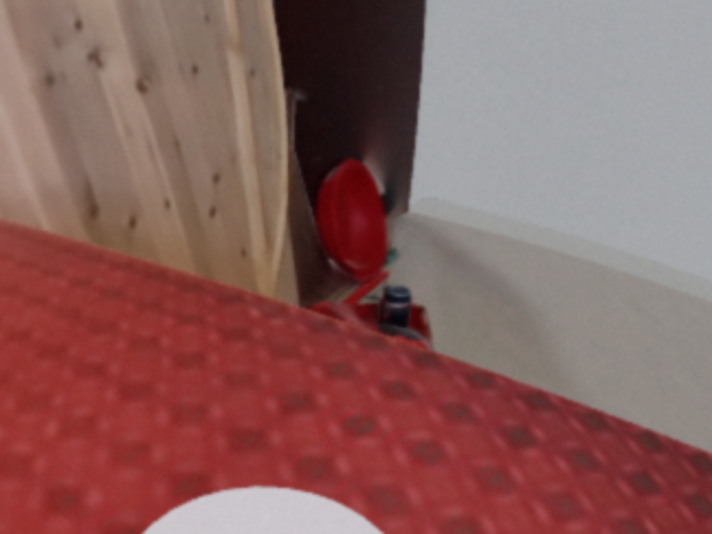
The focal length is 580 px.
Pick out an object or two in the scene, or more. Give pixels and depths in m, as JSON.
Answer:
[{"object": "red disc", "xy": [317, 201], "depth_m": 1.965}]

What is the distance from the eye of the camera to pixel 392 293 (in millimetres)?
1492

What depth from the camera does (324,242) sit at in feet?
6.44

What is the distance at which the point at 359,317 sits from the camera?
1.61m

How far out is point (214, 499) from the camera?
0.184 feet
